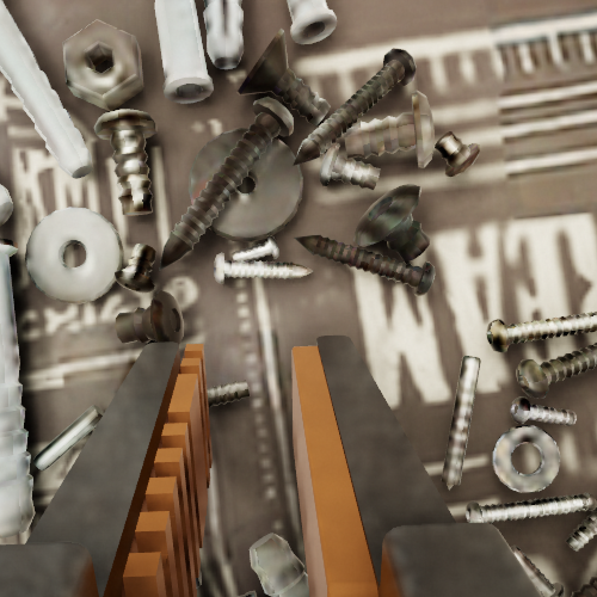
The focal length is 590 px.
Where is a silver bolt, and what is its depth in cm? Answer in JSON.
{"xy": [560, 504], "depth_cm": 8.1}
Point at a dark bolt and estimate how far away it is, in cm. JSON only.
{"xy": [401, 238], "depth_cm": 8.0}
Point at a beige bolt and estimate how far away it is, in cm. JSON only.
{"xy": [388, 140], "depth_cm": 8.1}
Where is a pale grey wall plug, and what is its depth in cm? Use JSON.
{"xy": [217, 19], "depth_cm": 8.2}
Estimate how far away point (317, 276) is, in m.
0.086
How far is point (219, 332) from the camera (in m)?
0.085
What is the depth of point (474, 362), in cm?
8.3
